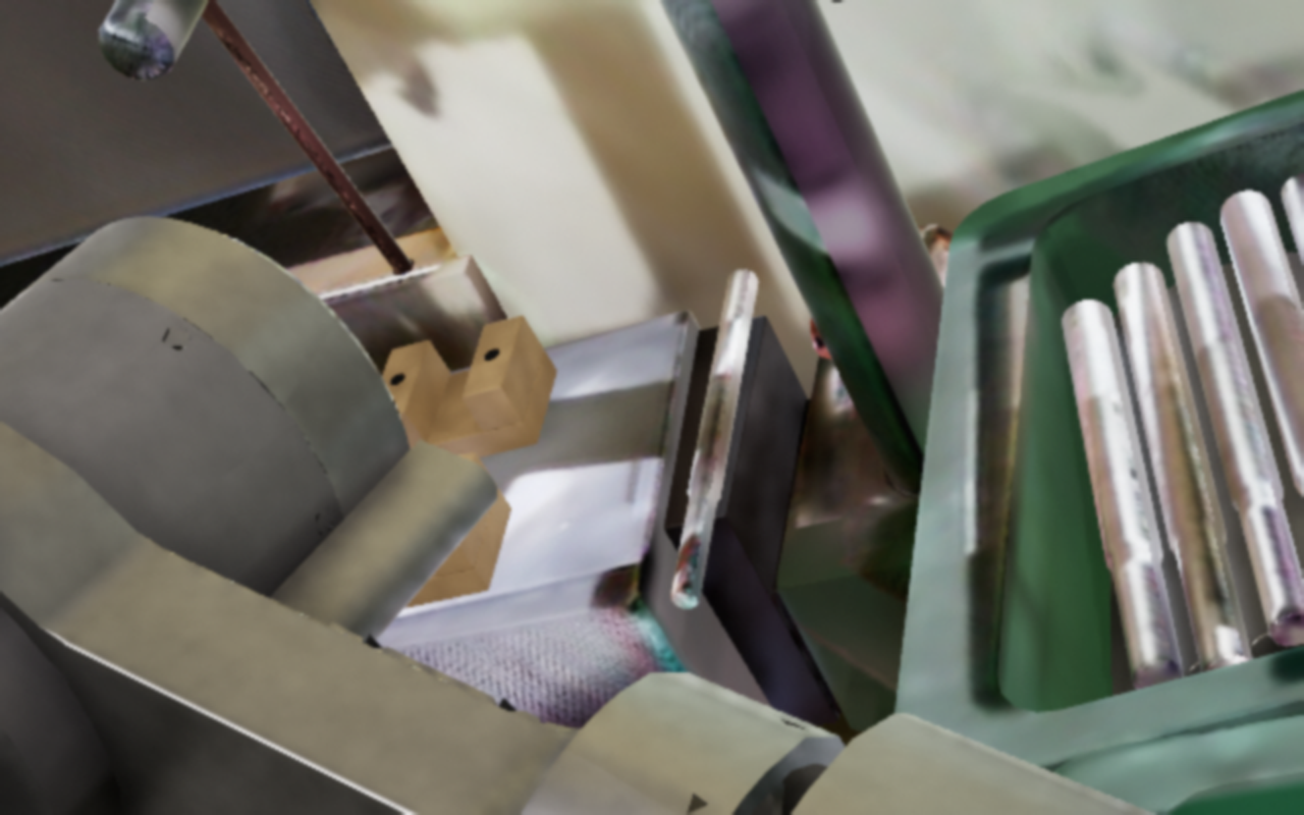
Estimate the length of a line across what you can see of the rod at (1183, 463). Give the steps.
Actual size ≈ 1.2 cm
Opposite edges: (1153, 471), (1207, 458)
Apparent size = √((1207 − 1153)² + (471 − 458)²) = 56 px
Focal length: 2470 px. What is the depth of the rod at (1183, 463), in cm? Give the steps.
Distance from the camera = focal length × actual size / apparent size = 2470 × 1.2 / 56 = 52.9 cm
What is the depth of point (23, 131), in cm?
82.2
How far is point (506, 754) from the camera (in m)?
0.265
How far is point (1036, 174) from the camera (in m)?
0.704
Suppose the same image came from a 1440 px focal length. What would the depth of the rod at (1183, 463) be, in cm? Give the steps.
Distance from the camera = focal length × actual size / apparent size = 1440 × 1.2 / 56 = 30.9 cm
